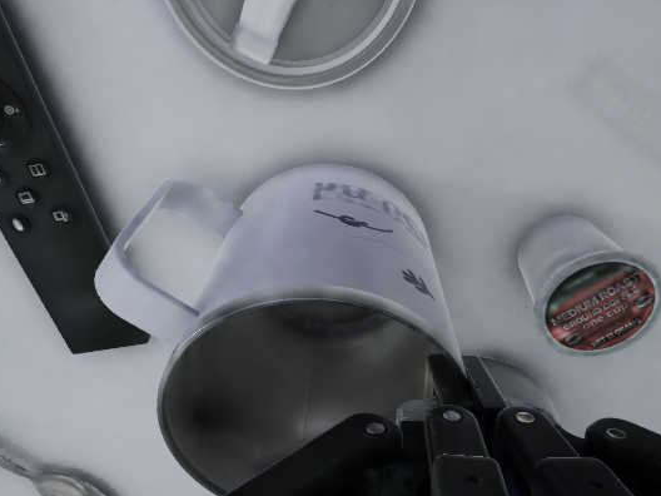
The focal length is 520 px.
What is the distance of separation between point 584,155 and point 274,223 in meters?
0.134

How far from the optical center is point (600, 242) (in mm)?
194

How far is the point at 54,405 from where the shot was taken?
11.24 inches

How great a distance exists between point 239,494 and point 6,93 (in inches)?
6.71

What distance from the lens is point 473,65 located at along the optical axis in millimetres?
194

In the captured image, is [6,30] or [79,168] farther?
[79,168]

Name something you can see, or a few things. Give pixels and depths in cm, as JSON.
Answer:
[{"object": "silver spoon", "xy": [50, 480], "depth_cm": 30.9}, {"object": "white mug", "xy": [292, 282], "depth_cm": 13.1}, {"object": "small container", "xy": [587, 286], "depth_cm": 18.7}]

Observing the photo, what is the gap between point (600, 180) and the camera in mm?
214

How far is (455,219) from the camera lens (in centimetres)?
22.5

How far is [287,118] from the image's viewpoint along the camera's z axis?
0.206m

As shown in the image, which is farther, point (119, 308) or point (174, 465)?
point (174, 465)

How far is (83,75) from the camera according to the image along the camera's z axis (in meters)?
0.201

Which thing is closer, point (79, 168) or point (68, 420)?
point (79, 168)

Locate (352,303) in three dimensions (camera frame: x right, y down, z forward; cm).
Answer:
(0.5, 1.3, 12.5)

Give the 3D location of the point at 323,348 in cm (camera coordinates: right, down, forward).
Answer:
(-0.3, 4.6, 23.6)

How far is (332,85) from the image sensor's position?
19.9 cm

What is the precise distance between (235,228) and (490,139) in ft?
0.353

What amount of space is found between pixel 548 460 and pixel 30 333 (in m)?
0.253
